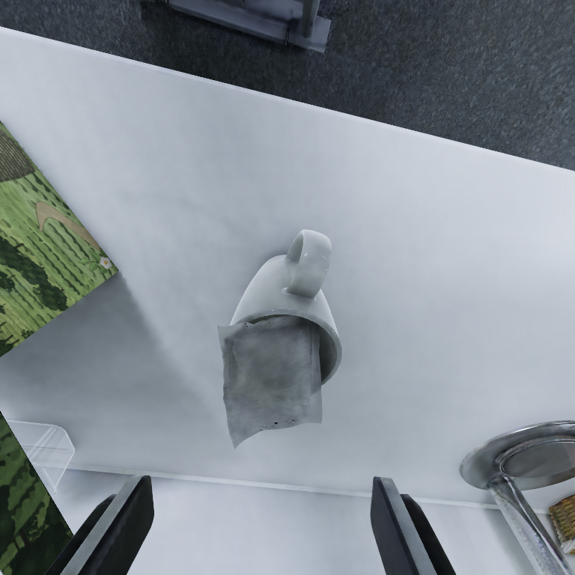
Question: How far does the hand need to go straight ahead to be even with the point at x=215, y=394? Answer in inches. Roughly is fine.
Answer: Approx. 8 inches.

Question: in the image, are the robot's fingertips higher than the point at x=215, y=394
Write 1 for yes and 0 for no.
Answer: 0.

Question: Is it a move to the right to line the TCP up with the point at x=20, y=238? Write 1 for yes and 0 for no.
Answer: 0

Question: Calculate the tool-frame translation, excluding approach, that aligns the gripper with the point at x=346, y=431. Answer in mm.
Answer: 100 millimetres right, then 171 millimetres down.

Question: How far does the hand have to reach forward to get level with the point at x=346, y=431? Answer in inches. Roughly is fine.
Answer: Approx. 9 inches.

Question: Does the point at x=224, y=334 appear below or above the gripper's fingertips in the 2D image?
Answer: Above.

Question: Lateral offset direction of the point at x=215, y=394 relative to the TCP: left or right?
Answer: Left.

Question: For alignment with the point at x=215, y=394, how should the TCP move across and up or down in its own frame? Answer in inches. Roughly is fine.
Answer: 3 inches left, then 4 inches down.

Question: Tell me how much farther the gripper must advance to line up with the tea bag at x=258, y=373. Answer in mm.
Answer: Approx. 31 millimetres.

